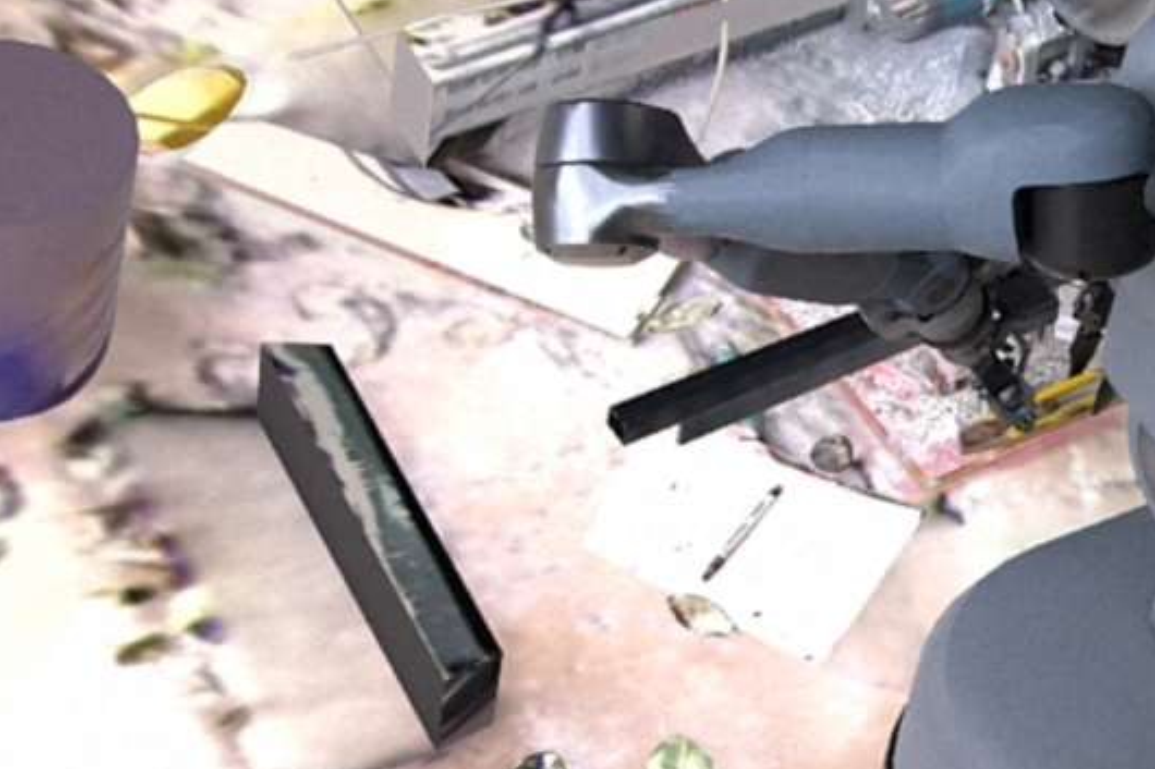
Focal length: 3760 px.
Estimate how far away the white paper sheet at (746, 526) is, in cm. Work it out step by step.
Physical span ≈ 24.5 cm
Edge pixels: (625, 464), (873, 591)
Apparent span = √((873 - 625)² + (591 - 464)²) = 279 px
Distance = focal length × physical span / apparent span = 3760 × 24.5 / 279 = 330.2 cm
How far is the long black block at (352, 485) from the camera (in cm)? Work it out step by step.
Physical span ≈ 38.2 cm
Edge pixels: (275, 342), (483, 728)
Apparent span = √((483 - 275)² + (728 - 342)²) = 438 px
Distance = focal length × physical span / apparent span = 3760 × 38.2 / 438 = 327.9 cm
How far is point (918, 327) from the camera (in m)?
2.959
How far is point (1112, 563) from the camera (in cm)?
293.7
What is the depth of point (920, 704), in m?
2.883
